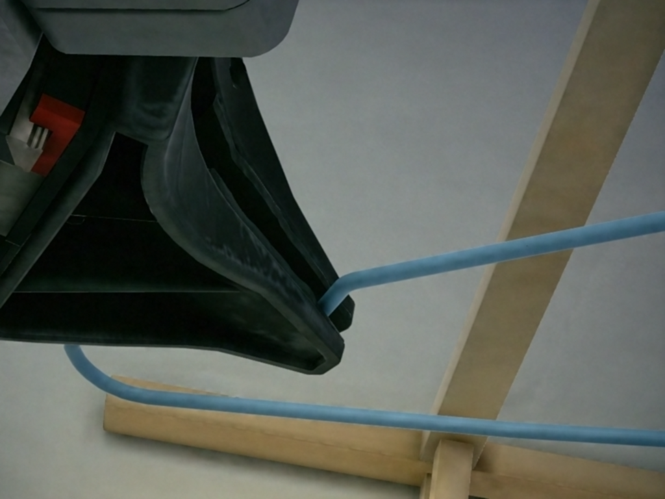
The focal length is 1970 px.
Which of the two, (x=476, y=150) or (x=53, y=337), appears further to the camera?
(x=476, y=150)

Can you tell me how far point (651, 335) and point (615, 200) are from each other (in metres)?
0.069

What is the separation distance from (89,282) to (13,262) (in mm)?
22

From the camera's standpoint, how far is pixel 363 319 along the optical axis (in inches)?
33.21

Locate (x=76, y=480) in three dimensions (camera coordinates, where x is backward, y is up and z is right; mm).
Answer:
(-790, -93, -102)

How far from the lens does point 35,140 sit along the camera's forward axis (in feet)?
1.071

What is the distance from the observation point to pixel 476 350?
2.303 ft

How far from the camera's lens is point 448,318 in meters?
0.849

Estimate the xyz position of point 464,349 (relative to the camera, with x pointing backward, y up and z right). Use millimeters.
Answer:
(-703, -36, 47)

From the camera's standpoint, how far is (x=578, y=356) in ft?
2.783

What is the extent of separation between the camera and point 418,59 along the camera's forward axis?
916mm

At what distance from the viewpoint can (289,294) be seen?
40.8 centimetres

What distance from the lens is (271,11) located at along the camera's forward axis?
0.288 meters

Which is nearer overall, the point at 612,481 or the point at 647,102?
the point at 612,481

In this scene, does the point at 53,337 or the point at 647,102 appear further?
the point at 647,102

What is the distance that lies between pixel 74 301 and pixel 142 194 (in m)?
0.060

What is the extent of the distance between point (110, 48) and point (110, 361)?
528mm

